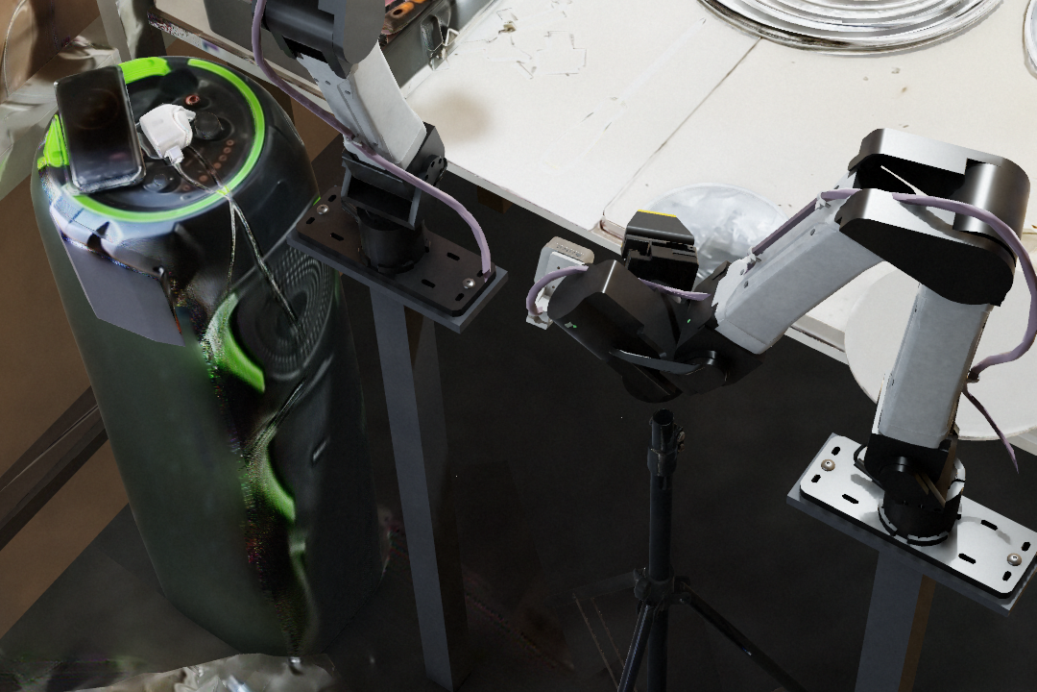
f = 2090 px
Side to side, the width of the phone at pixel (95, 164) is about 0.07 m.
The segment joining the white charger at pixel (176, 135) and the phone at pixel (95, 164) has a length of 0.09 m.
